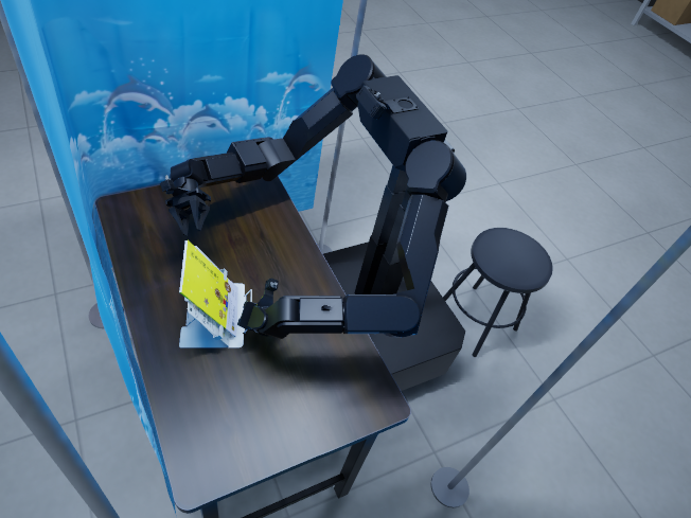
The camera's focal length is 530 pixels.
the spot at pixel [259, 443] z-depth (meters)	1.24
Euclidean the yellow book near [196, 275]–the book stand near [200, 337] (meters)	0.18
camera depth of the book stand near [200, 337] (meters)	1.39
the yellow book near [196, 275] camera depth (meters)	1.31
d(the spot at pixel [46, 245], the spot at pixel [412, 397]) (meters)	1.78
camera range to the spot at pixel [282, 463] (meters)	1.22
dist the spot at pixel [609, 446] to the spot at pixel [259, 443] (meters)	1.61
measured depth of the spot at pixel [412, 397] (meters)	2.20
